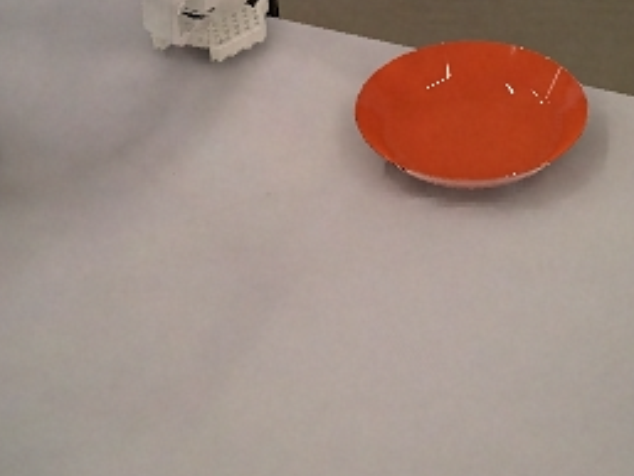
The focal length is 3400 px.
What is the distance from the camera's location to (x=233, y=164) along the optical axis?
2906mm

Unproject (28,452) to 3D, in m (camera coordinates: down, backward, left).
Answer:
(0.166, -2.629, 0.223)

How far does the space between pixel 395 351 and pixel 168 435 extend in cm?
20.0

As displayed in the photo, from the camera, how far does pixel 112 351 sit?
2.719 metres

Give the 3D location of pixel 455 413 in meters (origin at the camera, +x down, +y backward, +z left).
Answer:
(0.136, -2.647, -0.108)

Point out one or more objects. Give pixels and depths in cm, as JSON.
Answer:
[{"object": "orange plate", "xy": [529, 112], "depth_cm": 294.5}]

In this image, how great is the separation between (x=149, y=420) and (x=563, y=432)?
323 millimetres

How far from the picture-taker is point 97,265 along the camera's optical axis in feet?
9.203

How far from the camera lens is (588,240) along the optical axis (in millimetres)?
2809

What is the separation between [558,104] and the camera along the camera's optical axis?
2.932 meters

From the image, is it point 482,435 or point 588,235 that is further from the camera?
point 588,235

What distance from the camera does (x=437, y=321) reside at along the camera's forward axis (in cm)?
273.4

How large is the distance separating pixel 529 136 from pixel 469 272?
0.187 m

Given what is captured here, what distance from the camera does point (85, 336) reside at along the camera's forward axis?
273.4cm

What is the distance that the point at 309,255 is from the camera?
9.206ft

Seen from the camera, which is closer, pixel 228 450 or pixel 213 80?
pixel 228 450

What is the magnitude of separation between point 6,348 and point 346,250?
11.66 inches

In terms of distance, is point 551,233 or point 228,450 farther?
point 551,233
